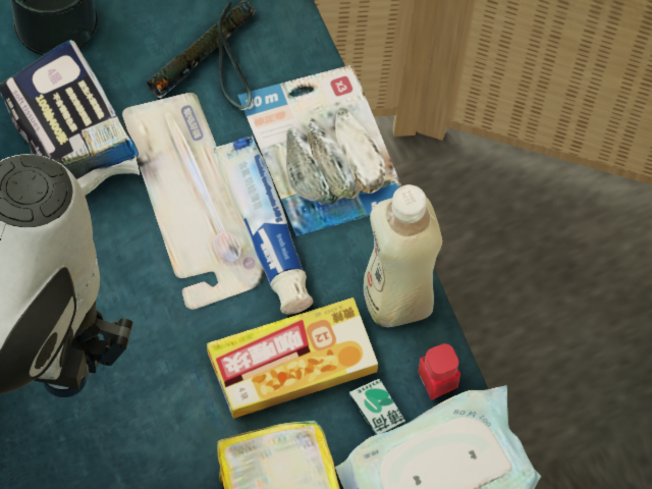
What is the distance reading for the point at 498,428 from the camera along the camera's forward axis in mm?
2044

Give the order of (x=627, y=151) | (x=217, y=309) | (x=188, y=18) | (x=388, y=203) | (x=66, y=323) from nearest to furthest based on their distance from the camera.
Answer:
1. (x=66, y=323)
2. (x=388, y=203)
3. (x=217, y=309)
4. (x=188, y=18)
5. (x=627, y=151)

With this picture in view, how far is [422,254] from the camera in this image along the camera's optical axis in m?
2.01

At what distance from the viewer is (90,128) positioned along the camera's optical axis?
2.19 m

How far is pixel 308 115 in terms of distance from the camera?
2249 millimetres

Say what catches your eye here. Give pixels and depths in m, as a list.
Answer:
- yellow food box (302, 344): 2.116 m
- small mint package (370, 404): 2.095 m
- blister pack (321, 185): 2.177 m
- milk tea bottle (401, 279): 2.059 m
- dark blue tissue pack (55, 108): 2.192 m

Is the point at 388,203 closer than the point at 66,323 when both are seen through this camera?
No

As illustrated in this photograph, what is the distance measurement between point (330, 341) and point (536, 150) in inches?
40.19

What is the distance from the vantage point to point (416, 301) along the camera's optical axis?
2110 millimetres

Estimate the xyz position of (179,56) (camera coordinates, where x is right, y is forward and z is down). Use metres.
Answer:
(-0.151, 2.252, -0.194)

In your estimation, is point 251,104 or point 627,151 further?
point 627,151

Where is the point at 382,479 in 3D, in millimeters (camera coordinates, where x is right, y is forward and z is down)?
(52, 2017, 217)

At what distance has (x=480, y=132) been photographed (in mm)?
3079

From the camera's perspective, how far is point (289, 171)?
2.19 meters

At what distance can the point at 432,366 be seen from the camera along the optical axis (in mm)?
2073

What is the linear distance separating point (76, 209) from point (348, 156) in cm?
57.6

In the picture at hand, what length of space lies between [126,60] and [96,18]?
0.192 ft

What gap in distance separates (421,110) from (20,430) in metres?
1.13
